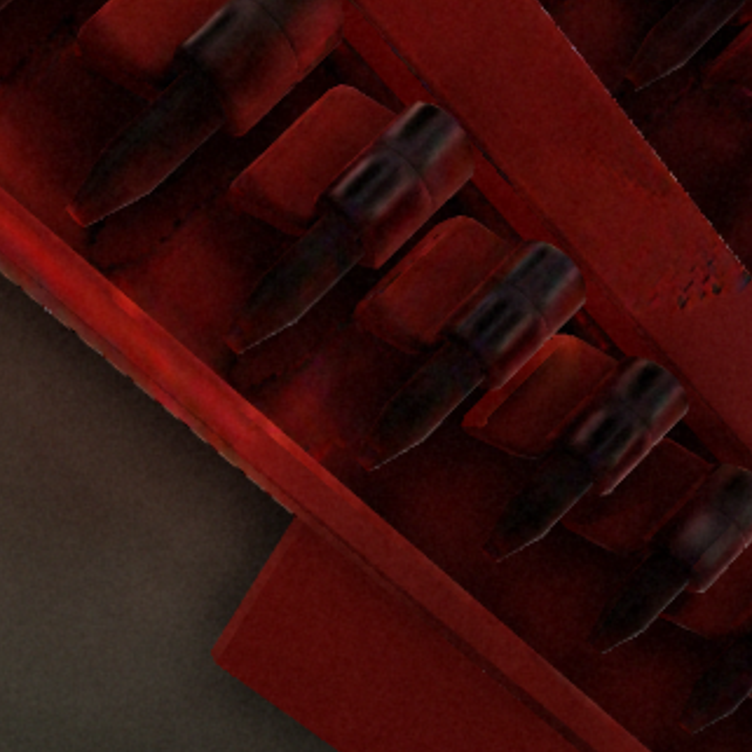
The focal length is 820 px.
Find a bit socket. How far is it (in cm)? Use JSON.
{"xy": [429, 162], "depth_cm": 9.8}
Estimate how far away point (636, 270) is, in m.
0.12
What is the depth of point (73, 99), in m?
0.10
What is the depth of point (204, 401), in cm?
9.7
